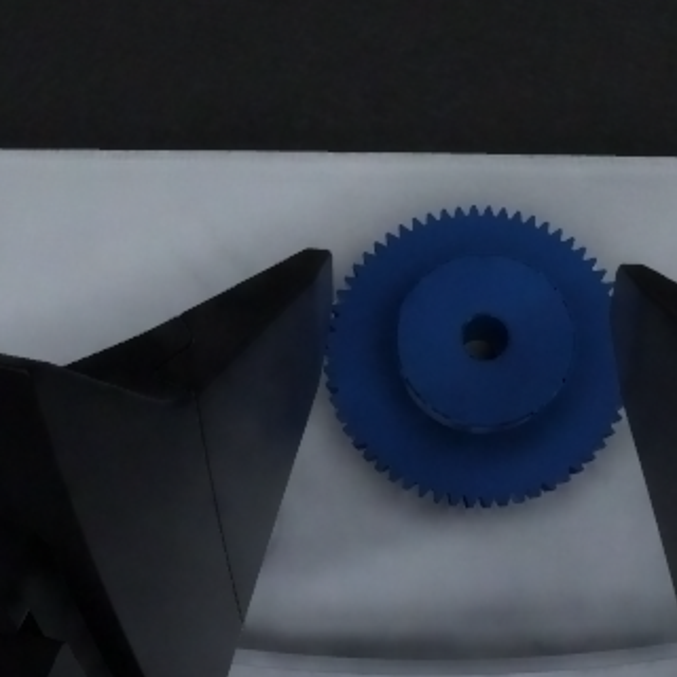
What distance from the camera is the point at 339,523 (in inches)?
5.63

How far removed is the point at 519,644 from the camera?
0.13 m

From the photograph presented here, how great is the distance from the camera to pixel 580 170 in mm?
155

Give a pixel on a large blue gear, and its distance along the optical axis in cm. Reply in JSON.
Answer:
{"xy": [373, 360], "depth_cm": 14.0}

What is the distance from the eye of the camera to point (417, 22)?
0.18 metres

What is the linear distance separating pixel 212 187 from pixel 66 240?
1.53 inches

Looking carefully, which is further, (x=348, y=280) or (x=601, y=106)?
(x=601, y=106)

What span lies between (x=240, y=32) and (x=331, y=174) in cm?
5.6

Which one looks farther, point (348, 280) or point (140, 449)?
point (348, 280)

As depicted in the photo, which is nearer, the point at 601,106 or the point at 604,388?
the point at 604,388

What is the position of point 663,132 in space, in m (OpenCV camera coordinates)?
(0.083, -0.051, 0.162)

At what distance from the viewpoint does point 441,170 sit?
6.26 inches

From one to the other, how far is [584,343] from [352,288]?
0.05 meters

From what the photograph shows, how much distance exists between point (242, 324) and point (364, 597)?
82mm

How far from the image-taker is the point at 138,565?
0.187 ft

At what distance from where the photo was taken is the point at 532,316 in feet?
0.42

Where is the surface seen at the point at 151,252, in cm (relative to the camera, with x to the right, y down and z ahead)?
(-4.4, -1.9, 16.1)

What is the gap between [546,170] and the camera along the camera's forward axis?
0.512ft
